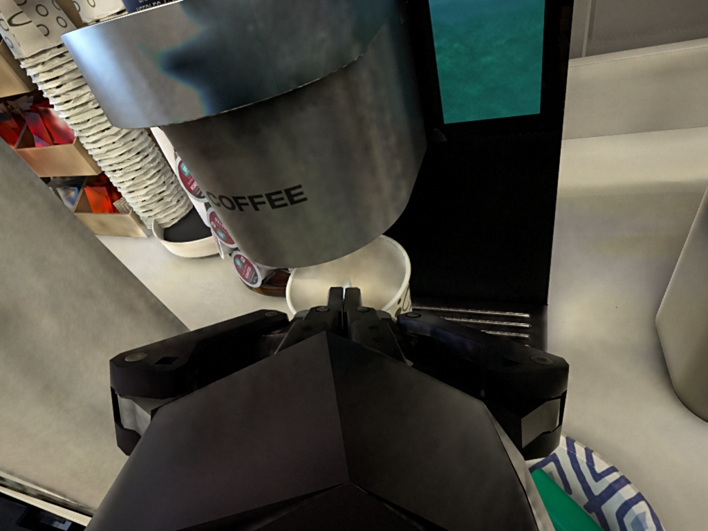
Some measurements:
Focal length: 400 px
Distance of pixel (262, 131) from the lens?
A: 0.100 m
B: 0.060 m
C: 0.165 m
D: 0.275 m
C: 0.165 m
Distance of pixel (531, 431) from the lens?
A: 0.173 m
B: 0.103 m
C: 0.061 m
D: 0.292 m
B: 0.103 m
Distance of pixel (704, 12) from the lens?
A: 0.224 m
B: 0.455 m
B: 0.455 m
Distance of pixel (32, 333) from the lens?
A: 0.098 m
B: 0.210 m
B: 0.210 m
Distance of pixel (649, 87) from the lens?
A: 1.271 m
B: 2.016 m
C: 0.801 m
D: 0.505 m
D: 0.505 m
Distance of pixel (534, 71) from the lens?
A: 0.222 m
B: 0.102 m
A: 0.222 m
